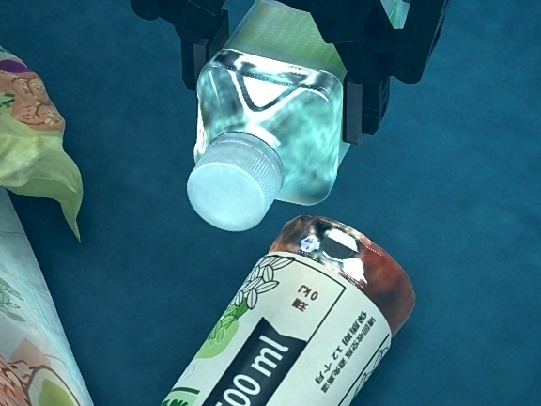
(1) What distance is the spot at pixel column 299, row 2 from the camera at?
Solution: 1.08 m
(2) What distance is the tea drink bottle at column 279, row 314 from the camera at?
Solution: 1.18 m
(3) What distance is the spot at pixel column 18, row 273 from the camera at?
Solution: 1.25 m
